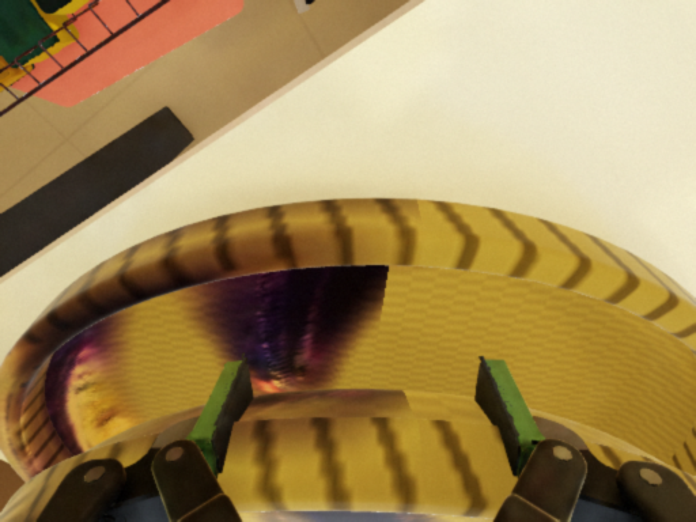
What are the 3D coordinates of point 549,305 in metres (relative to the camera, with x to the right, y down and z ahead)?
(0.110, 0.024, 0.206)

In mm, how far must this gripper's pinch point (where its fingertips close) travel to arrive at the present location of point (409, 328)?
70

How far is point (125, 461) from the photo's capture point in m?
0.12

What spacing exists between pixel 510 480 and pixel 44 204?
0.80m

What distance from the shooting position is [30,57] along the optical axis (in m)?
0.38

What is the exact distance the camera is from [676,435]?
0.24 metres

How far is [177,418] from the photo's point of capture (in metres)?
0.15

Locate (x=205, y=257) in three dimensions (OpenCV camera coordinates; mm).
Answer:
(-44, -1, 118)

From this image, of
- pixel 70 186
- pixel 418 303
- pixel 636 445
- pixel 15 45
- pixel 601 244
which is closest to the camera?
pixel 601 244

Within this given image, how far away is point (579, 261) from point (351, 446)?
0.295 ft

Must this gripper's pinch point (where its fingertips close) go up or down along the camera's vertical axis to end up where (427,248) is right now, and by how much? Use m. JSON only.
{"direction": "up", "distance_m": 0.044}

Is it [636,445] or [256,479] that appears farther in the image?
[636,445]

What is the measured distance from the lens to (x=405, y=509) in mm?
105

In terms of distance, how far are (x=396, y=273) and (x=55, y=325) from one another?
0.14m

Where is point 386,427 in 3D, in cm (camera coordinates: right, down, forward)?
(1.2, 5.1, 11.6)

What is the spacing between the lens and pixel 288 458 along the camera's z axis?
0.11 m

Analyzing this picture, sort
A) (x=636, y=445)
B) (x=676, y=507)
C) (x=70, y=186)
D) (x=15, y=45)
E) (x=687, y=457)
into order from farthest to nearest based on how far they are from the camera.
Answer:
(x=70, y=186) → (x=15, y=45) → (x=636, y=445) → (x=687, y=457) → (x=676, y=507)

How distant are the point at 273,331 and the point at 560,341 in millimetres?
170

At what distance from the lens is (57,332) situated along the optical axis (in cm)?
14.2

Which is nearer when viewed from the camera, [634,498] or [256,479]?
[634,498]

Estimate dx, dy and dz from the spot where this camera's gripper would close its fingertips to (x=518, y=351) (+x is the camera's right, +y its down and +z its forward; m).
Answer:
(0.098, 0.015, 0.075)

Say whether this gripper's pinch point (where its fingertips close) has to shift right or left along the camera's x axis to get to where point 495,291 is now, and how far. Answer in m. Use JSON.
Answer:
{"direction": "right", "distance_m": 0.072}

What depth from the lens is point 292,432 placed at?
0.12m

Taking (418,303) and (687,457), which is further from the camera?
(687,457)

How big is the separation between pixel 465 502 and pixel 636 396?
0.22 metres

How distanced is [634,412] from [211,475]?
288 millimetres

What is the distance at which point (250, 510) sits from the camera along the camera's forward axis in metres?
0.11
